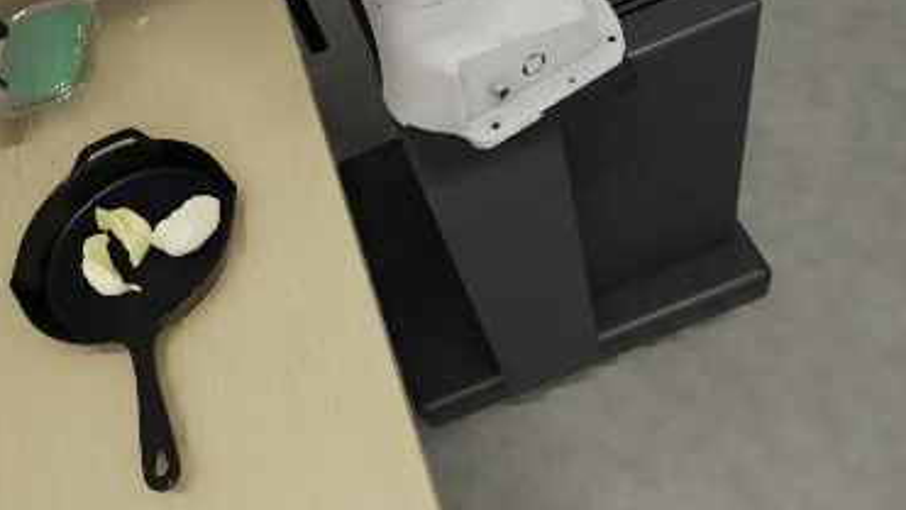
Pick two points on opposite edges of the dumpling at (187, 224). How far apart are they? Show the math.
Actual size: about 6.5 cm
Endpoints: (163, 249), (215, 198)
Size in pixels = sqrt((215 - 163)^2 + (249 - 198)^2) = 73 px
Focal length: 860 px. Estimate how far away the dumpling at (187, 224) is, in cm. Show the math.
Distance from the camera = focal length * actual size / size in pixels = 860 * 6.5 / 73 = 76.6 cm
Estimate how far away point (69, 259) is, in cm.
80.9
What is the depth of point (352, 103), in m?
1.842
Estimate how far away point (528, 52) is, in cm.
71.8
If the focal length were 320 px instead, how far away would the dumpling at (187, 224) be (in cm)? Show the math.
Distance from the camera = focal length * actual size / size in pixels = 320 * 6.5 / 73 = 28.5 cm
